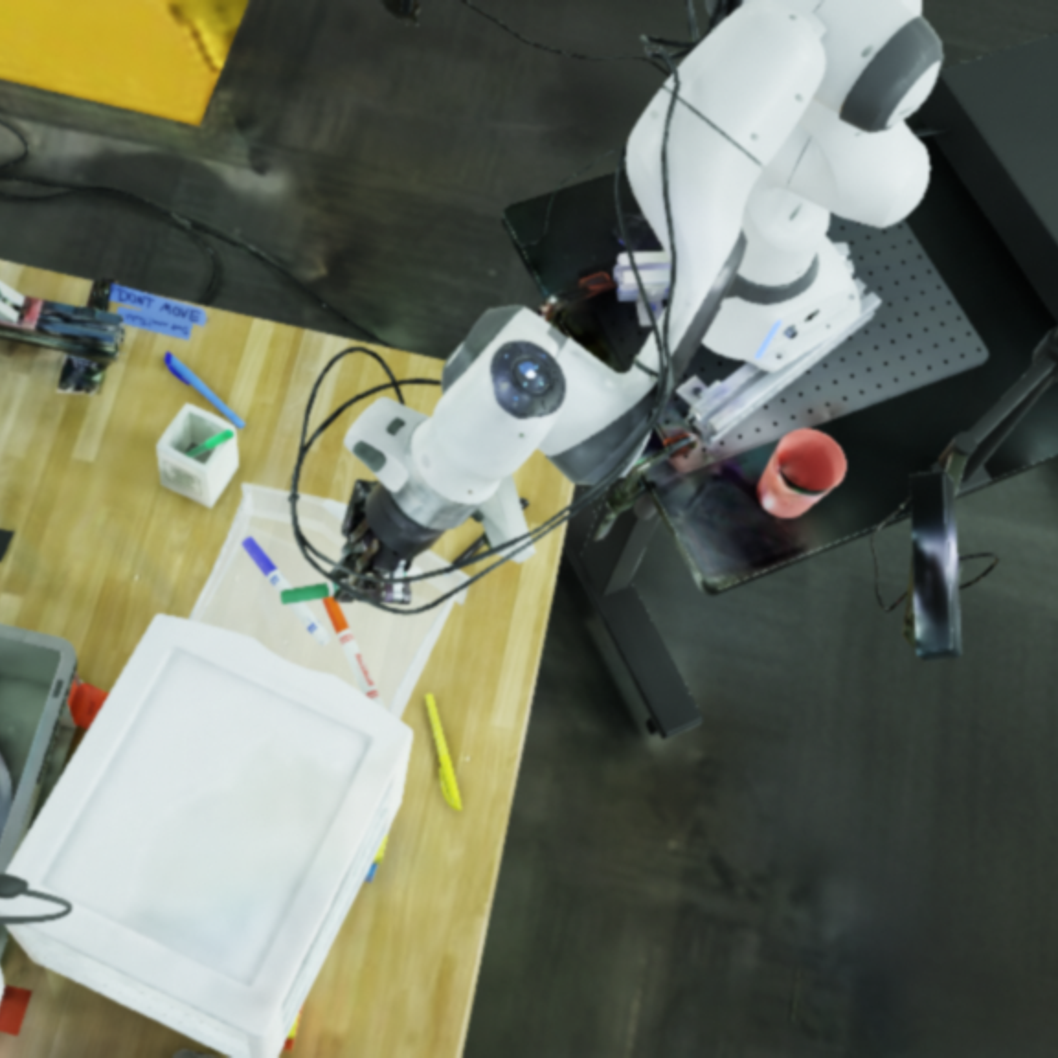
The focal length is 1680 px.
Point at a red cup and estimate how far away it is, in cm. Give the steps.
Location: (816, 472)
Opposite edges: (764, 506), (831, 439)
Apparent size = √((831 - 764)² + (506 - 439)²) = 95 px
Physical size ≈ 11.7 cm
Distance from the camera = focal length × physical size / apparent size = 1680 × 11.7 / 95 = 206.9 cm
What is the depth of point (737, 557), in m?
2.01
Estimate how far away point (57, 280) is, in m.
2.09
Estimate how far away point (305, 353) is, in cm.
207.7
